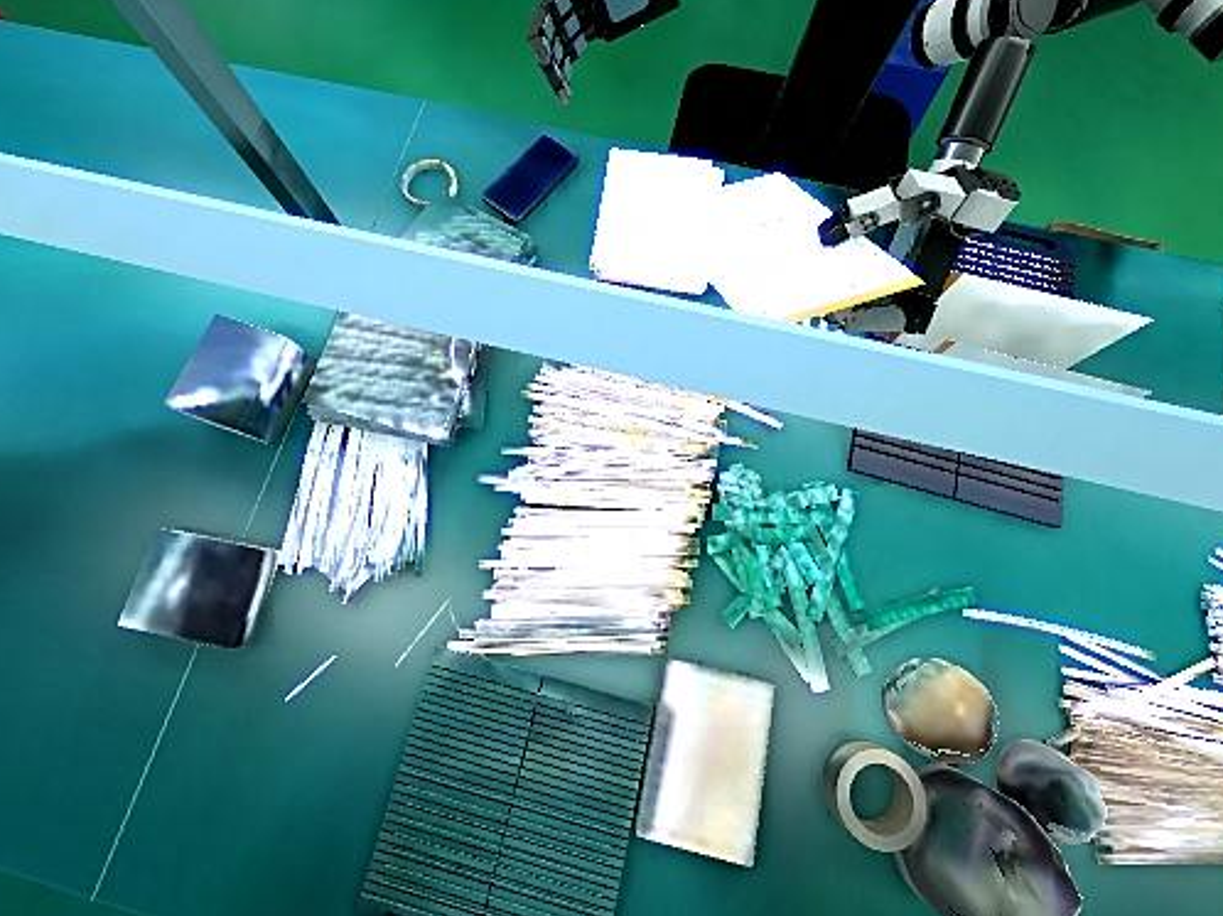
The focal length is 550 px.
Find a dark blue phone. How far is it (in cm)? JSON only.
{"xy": [536, 185], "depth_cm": 88.7}
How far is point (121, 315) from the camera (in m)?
0.843
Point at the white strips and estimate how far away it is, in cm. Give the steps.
Location: (384, 480)
Edges: (294, 505), (424, 531)
Size in the image = √((424 - 294)² + (531 - 505)²) = 133 px
Real size ≈ 17.9 cm
Depth = focal length · real size / size in the image = 550 · 17.9 / 133 = 74.0 cm
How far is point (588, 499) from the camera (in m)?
0.741
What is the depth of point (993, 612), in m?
0.712
